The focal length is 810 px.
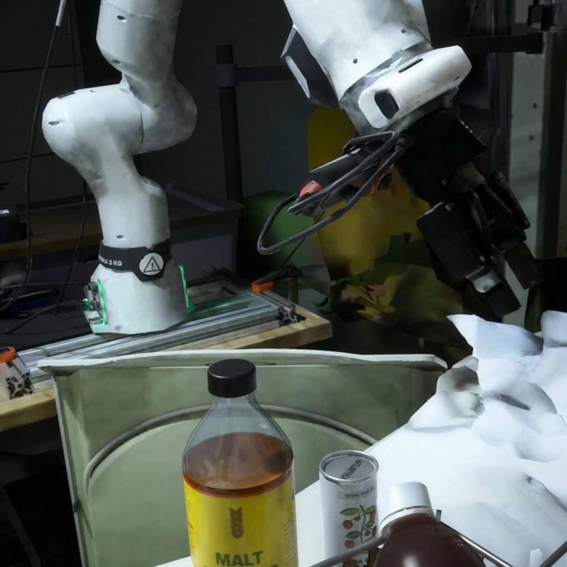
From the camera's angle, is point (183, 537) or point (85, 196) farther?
point (85, 196)

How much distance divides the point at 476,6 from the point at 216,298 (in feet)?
2.349

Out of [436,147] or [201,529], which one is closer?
[201,529]

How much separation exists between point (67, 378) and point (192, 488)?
0.716m

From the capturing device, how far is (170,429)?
1095 millimetres

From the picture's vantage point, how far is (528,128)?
209.7 cm

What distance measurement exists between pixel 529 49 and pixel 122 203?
84.2 centimetres

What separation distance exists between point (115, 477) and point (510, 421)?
0.680 m

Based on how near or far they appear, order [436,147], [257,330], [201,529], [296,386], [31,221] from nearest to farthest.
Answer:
[201,529] → [436,147] → [296,386] → [257,330] → [31,221]

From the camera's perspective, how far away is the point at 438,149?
25.62 inches

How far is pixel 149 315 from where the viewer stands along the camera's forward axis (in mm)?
1315

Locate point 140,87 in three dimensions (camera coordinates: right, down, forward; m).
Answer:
(-0.217, -0.297, 1.231)

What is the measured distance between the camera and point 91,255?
1380mm

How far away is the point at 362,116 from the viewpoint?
668 millimetres

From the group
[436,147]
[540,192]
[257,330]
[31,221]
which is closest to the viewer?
[436,147]

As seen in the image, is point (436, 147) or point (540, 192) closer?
point (436, 147)

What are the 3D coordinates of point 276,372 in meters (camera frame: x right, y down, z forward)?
(-0.010, 0.115, 1.040)

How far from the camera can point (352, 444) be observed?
1.076 m

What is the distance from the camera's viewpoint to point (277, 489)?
1.614ft

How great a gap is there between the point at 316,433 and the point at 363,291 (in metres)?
1.623

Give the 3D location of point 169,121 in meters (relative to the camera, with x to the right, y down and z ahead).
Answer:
(-0.178, -0.252, 1.264)

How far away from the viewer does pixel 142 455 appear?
1.110 metres

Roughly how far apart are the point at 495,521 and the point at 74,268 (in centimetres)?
113.1
